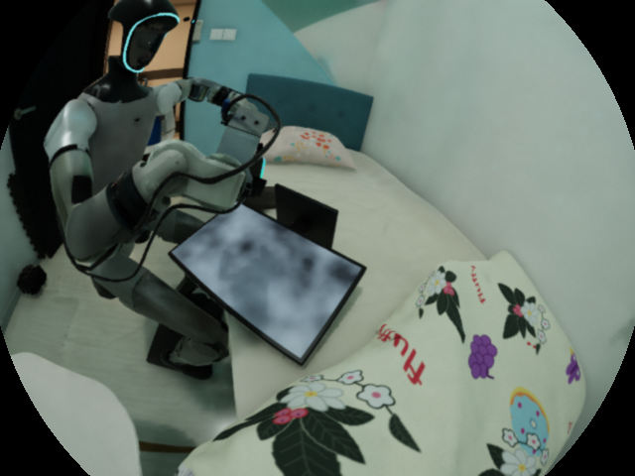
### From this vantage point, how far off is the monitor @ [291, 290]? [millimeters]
429 millimetres

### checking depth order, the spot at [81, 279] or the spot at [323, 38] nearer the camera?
the spot at [81, 279]

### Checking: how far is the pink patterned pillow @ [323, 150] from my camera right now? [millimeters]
1184 millimetres

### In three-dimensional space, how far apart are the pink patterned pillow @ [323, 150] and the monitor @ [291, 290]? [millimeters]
958 millimetres

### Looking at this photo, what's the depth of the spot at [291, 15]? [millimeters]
1035 millimetres

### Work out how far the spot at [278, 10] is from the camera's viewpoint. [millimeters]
988 millimetres

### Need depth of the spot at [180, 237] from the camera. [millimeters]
631 millimetres

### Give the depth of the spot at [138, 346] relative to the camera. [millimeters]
622 millimetres

